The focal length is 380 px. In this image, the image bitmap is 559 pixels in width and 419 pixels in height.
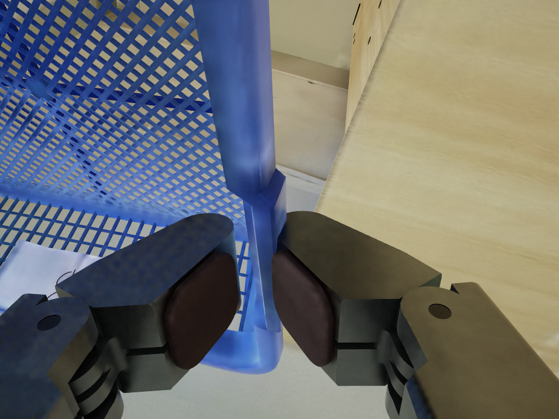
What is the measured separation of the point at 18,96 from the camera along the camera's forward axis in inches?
9.36

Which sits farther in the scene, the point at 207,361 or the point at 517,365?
the point at 207,361

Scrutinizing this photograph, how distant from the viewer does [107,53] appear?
196mm

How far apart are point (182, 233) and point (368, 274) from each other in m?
0.060

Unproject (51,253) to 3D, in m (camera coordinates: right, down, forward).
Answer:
(-0.174, 0.034, 0.289)

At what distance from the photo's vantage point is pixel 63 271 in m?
0.281

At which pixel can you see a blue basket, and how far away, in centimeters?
[251,135], 8.9 centimeters

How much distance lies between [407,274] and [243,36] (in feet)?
0.234

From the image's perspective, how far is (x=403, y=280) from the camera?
99 mm

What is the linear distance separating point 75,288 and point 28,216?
25.9 cm

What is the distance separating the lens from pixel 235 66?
0.247ft

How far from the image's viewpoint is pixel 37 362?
7.8cm

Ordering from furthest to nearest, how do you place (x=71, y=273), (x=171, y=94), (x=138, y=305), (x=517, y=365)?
(x=71, y=273)
(x=171, y=94)
(x=138, y=305)
(x=517, y=365)

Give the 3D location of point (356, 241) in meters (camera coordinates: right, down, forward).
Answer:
(0.023, 0.010, 0.116)

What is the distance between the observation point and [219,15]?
68 millimetres

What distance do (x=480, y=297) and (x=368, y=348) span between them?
3.1 centimetres

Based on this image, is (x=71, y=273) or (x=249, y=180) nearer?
(x=249, y=180)

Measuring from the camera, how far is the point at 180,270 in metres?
0.106
